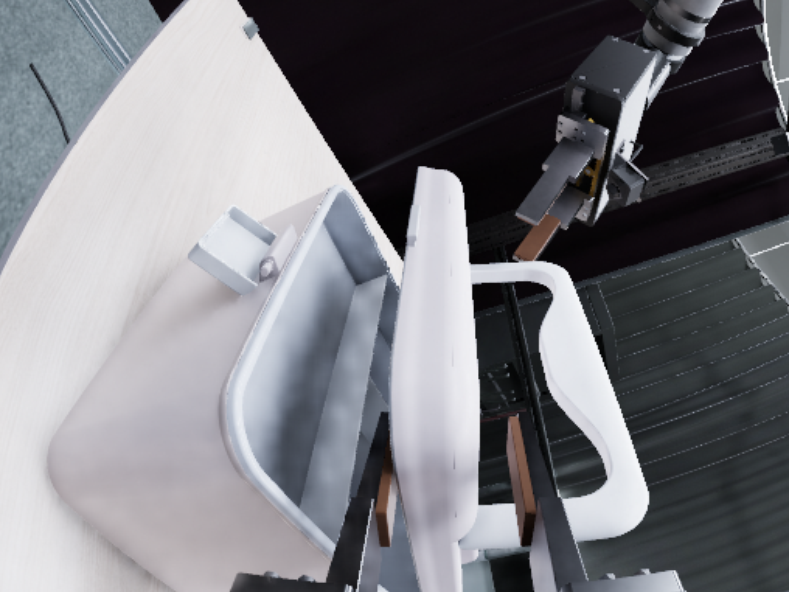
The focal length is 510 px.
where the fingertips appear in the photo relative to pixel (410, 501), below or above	above
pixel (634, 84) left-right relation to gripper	right
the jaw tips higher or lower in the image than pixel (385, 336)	lower
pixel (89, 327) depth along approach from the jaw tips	0.060 m
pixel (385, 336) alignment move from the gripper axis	left: 0.049 m; down: 0.059 m
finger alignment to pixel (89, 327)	left: 0.194 m; up: 0.008 m
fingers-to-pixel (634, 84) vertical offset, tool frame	up: 0.127 m
